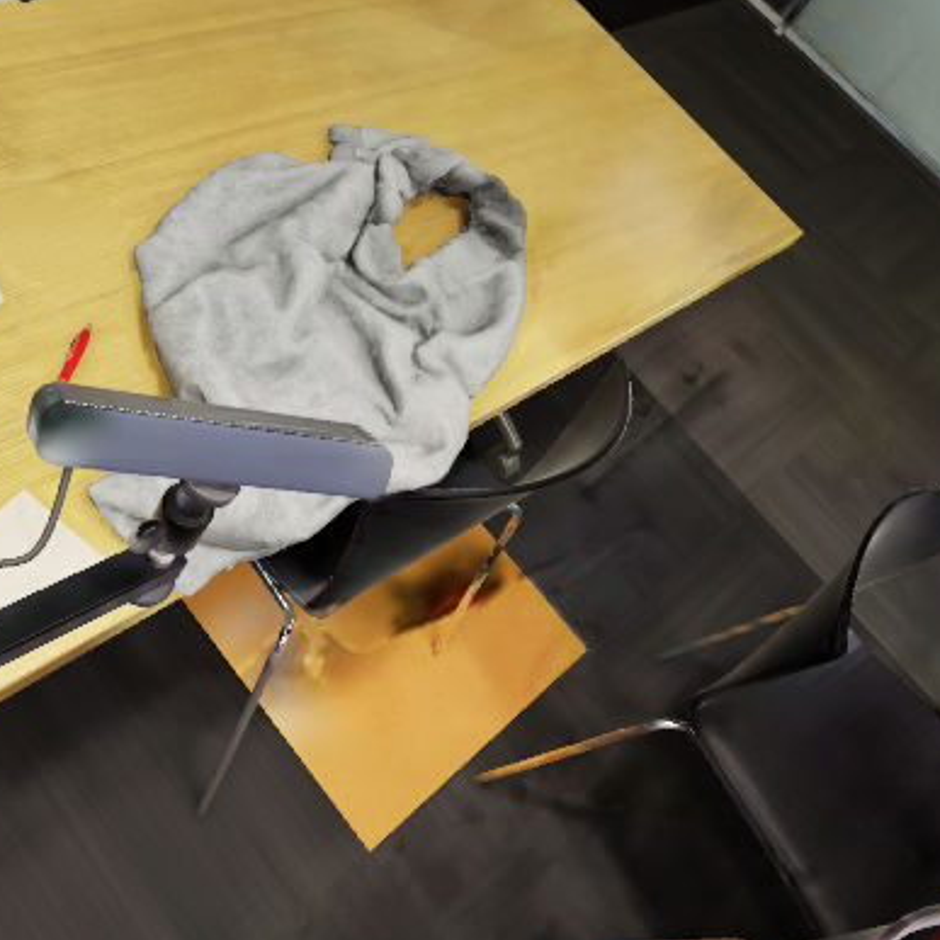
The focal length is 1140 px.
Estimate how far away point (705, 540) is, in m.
2.474
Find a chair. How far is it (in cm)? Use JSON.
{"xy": [355, 552], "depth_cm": 127.8}
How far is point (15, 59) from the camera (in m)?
1.344
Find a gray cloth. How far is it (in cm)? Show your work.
Location: (275, 256)
Endpoints: (170, 207), (502, 361)
Apparent span = √((502 − 170)² + (361 − 207)²) = 366 px
True span ≈ 41.8 cm
Depth = focal length × true span / apparent span = 1140 × 41.8 / 366 = 130.2 cm
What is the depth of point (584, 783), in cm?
200.2
